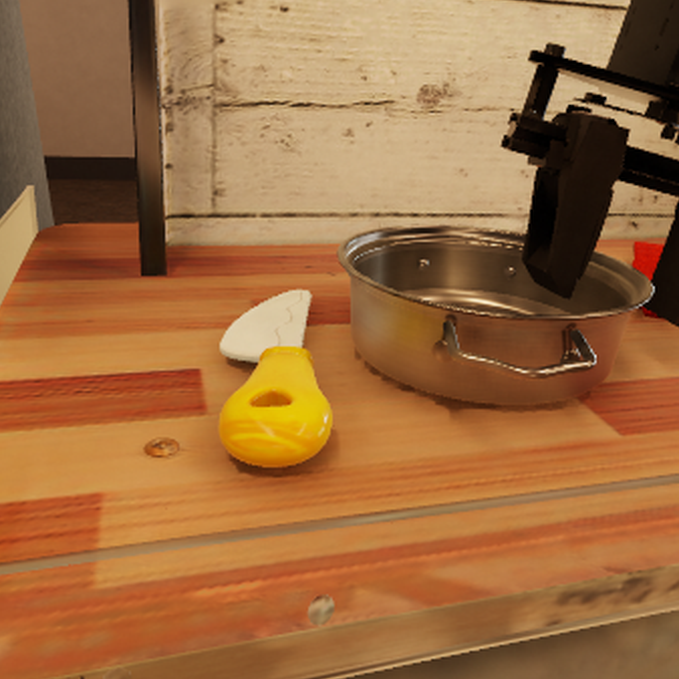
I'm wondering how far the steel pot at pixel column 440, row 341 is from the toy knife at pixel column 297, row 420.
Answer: 5.1 cm
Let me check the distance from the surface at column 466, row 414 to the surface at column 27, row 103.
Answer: 58.8 cm
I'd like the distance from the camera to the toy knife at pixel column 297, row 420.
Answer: 16.1 cm
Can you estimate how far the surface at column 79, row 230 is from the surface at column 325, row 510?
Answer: 25.1 cm
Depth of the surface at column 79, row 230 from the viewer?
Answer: 35.2 cm
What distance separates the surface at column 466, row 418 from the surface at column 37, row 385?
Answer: 11.9 cm
